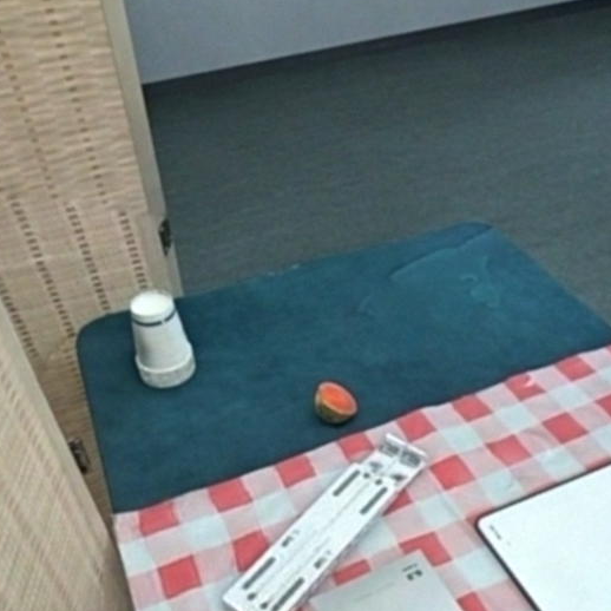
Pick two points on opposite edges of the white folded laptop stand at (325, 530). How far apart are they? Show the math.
Real span ≈ 6.3 cm
Edge pixels: (306, 512), (347, 551)
Span in pixels = √((347 − 306)² + (551 − 512)²) = 57 px
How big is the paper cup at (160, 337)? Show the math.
Real span ≈ 10.7 cm
Edge pixels: (155, 290), (165, 372)
Span in pixels = √((165 − 155)² + (372 − 290)²) = 83 px
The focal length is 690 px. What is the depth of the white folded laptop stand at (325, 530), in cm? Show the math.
Depth = focal length × real span ÷ span in pixels = 690 × 6.3 ÷ 57 = 76.3 cm
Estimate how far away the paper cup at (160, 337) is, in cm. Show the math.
Depth = focal length × real span ÷ span in pixels = 690 × 10.7 ÷ 83 = 89.0 cm
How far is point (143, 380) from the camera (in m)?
0.936
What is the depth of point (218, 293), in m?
1.081
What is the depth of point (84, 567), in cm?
68.8
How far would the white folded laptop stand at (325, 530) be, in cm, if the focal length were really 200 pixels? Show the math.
Depth = focal length × real span ÷ span in pixels = 200 × 6.3 ÷ 57 = 22.1 cm
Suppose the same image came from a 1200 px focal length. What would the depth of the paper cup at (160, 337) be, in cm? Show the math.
Depth = focal length × real span ÷ span in pixels = 1200 × 10.7 ÷ 83 = 154.7 cm
